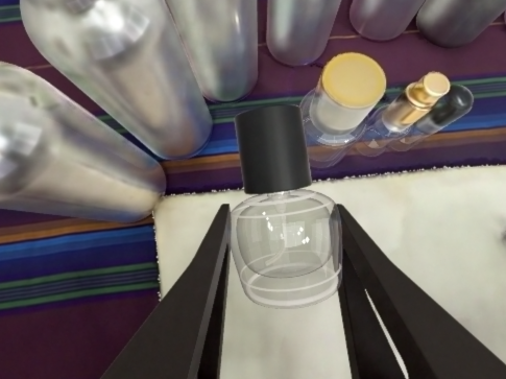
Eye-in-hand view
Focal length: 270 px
How close are the fingertips to the silver aluminum bottle at (126, 66), distance-wise? Answer in a sentence. -> The silver aluminum bottle at (126, 66) is 0.086 m away.
